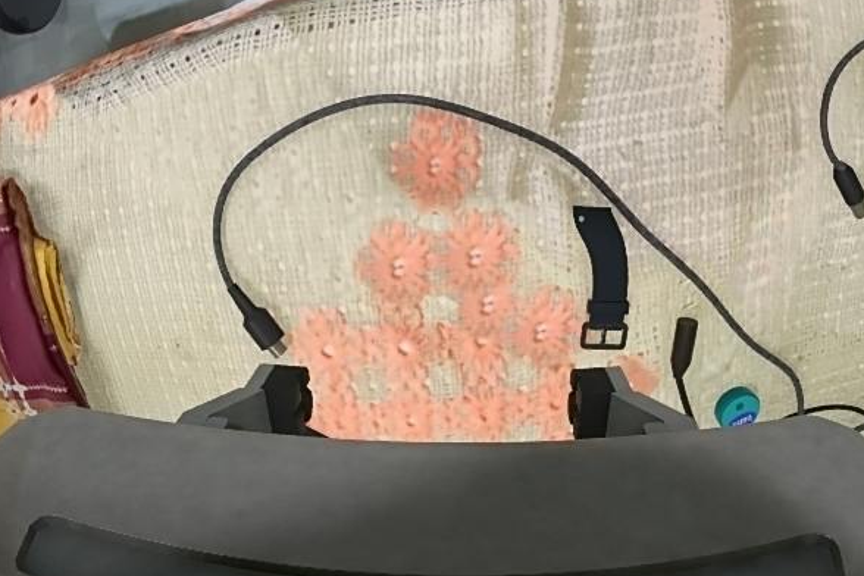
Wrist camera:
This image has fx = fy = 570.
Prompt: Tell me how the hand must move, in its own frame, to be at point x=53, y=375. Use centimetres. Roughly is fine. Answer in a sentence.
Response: The hand-frame displacement from the fingertips to point x=53, y=375 is 27 cm to the left, 9 cm down and 12 cm forward.

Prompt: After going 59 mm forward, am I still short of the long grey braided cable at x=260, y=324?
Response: Yes.

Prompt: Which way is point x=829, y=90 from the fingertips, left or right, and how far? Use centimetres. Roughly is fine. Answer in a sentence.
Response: The sideways correction needed to align the end effector with point x=829, y=90 is 22 cm to the right.

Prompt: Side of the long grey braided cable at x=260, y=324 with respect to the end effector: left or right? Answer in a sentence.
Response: With the gripper as reference, the long grey braided cable at x=260, y=324 sits to the left.

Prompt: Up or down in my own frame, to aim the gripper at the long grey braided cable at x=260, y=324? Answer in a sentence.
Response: To aim directly at the long grey braided cable at x=260, y=324, the end effector must shift, in its own frame, down.

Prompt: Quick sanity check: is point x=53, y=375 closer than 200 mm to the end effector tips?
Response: No.

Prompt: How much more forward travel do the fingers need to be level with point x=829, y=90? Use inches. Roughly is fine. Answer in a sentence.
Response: The forward offset of point x=829, y=90 from the gripper's fingertips along the approach axis is 6 in.

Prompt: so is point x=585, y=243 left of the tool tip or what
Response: No.

